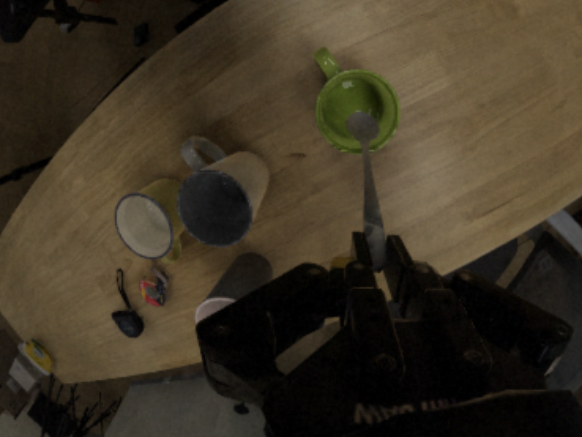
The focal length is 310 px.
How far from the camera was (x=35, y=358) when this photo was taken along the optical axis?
0.741 metres

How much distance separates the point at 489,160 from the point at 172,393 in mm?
1991

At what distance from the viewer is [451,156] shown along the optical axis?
1.215ft

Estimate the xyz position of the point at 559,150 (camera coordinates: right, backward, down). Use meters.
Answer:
(0.416, -0.336, -0.099)

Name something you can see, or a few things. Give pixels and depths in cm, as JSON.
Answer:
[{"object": "spoon", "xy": [358, 122], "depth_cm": 25.1}, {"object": "dark blue tape measure", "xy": [125, 319], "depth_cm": 53.9}, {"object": "yellow cup", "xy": [160, 231], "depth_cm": 44.8}, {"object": "yellow packet", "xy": [30, 349], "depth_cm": 72.5}, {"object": "tape dispenser", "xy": [163, 278], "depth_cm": 49.3}]

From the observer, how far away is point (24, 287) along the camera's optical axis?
2.088ft

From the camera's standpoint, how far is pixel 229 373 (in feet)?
0.261

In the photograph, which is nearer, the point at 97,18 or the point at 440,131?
the point at 440,131

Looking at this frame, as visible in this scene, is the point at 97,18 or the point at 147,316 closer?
the point at 97,18

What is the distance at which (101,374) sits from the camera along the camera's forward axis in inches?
28.74

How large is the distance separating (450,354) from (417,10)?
1.293 feet

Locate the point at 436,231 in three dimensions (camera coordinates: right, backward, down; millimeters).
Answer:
(214, -417, 21)

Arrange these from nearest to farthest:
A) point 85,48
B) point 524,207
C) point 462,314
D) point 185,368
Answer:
point 462,314
point 524,207
point 85,48
point 185,368

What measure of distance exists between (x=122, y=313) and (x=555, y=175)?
0.839 metres

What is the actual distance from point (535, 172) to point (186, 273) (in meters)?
0.594

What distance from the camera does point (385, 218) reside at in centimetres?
41.9

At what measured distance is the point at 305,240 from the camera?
448 mm

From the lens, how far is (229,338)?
0.081 metres
